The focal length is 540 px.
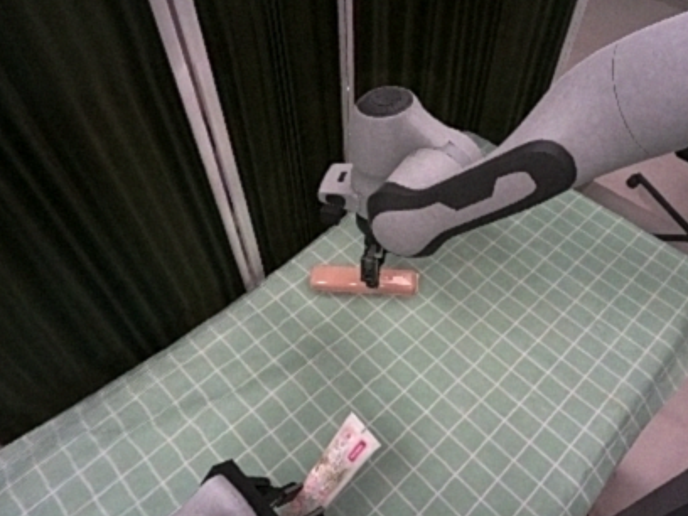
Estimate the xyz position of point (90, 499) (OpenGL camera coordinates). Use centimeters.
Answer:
(-35.1, -33.8, -77.8)

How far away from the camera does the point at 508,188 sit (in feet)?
1.637

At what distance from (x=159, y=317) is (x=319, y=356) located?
28.8cm

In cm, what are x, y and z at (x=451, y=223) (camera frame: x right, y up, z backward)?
(11.4, 3.7, -56.0)

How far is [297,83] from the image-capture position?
1.148 metres

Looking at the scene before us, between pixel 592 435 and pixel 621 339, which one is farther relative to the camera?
pixel 621 339

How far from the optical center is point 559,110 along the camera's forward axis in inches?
18.27

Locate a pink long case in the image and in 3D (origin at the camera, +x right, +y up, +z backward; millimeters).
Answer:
(333, 280), at (-17, -41, -964)

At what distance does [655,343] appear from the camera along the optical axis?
884 millimetres

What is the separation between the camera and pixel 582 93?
0.451m

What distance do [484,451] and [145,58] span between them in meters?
0.699

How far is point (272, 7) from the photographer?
2.957 feet

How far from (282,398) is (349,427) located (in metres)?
0.247

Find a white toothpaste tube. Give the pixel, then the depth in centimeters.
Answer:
[333, 467], 62.9 centimeters

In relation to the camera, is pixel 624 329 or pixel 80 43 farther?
pixel 624 329

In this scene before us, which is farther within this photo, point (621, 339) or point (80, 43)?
point (621, 339)

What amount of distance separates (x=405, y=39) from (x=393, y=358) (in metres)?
0.691

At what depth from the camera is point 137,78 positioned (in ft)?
2.162

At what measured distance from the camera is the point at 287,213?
3.596 feet
